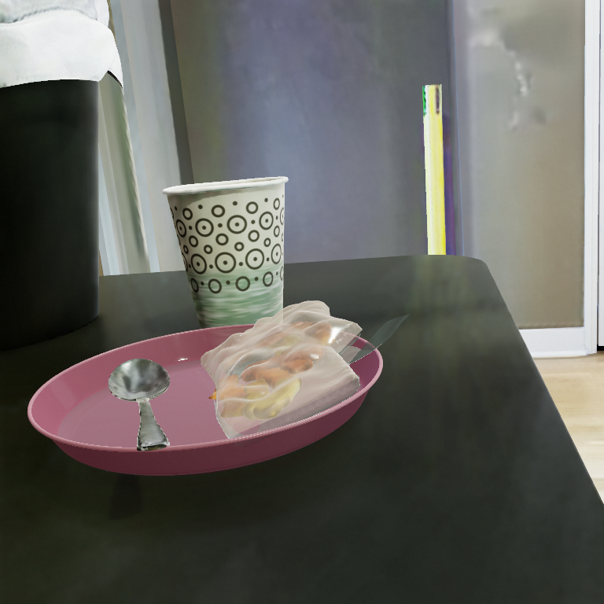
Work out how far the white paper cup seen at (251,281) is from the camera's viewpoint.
47.4 centimeters
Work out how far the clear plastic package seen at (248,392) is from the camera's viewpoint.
33.6 centimeters
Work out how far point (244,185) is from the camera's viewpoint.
45.0 centimeters
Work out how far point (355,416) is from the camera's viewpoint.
35.5 centimeters
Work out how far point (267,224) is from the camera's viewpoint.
47.1 centimeters
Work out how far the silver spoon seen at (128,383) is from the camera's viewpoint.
41.5 centimeters
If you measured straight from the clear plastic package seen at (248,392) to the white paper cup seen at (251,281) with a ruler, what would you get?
15.0 centimeters
